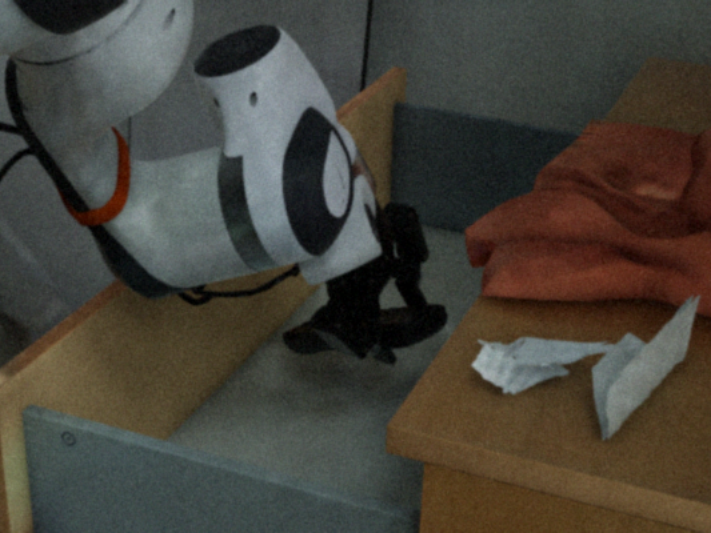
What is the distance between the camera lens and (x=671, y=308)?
41.12 inches

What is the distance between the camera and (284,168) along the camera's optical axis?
0.966 metres

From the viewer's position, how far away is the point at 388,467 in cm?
125.1

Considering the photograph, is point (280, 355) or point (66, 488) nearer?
point (66, 488)

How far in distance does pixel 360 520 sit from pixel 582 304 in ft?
0.778

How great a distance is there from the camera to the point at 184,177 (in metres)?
0.993

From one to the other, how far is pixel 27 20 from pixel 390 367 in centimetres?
82.6

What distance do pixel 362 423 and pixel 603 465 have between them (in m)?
0.473

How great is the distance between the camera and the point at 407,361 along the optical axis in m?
1.415

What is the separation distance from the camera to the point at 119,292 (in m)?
1.152

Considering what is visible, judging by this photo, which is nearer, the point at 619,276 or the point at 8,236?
the point at 619,276

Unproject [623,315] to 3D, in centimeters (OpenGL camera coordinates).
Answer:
(19.8, -3.6, -103.4)

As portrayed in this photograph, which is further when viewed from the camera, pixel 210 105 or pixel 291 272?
pixel 291 272

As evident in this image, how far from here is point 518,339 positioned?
0.999 meters

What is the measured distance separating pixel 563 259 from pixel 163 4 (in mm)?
396

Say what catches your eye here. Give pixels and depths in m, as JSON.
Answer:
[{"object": "white paper wipe", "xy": [639, 359], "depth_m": 0.890}, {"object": "orange cloth", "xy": [662, 241], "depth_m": 1.049}]

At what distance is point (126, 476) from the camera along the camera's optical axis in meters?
1.032

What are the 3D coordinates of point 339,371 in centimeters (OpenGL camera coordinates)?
(-1.6, -10.4, -139.6)
